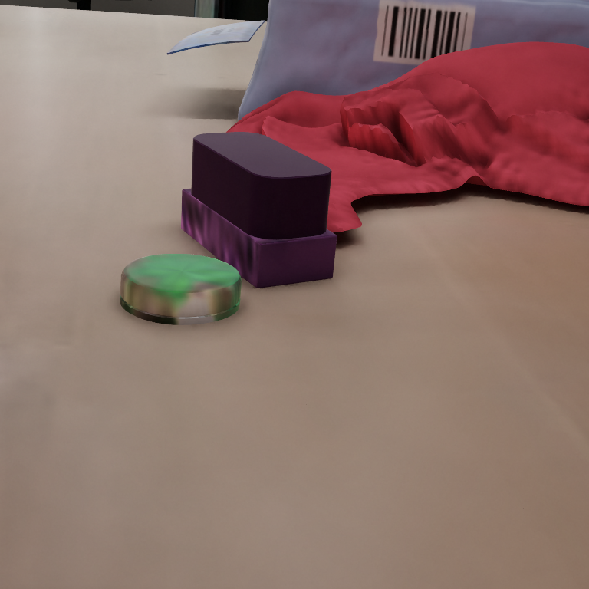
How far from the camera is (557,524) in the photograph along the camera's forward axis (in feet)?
0.676

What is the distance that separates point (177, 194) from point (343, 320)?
137mm

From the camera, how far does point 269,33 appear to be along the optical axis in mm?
523

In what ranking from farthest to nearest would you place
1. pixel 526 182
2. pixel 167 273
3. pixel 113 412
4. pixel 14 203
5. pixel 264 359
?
pixel 526 182, pixel 14 203, pixel 167 273, pixel 264 359, pixel 113 412

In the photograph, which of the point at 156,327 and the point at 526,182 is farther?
the point at 526,182

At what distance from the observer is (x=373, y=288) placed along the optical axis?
32.5 cm

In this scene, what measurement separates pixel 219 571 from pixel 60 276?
155 millimetres

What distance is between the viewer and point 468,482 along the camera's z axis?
0.717ft

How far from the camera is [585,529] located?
20.5 cm

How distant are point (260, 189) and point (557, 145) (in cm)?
19.1

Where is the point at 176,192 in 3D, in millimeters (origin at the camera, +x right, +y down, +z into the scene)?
(-50, -43, 411)

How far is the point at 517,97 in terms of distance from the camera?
452 mm

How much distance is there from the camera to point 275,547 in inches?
7.51

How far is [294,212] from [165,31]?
60.8 centimetres

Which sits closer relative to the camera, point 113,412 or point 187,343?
point 113,412

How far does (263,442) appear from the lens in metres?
0.228

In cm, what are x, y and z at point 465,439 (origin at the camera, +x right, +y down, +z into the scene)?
(4.1, 3.5, 23.6)
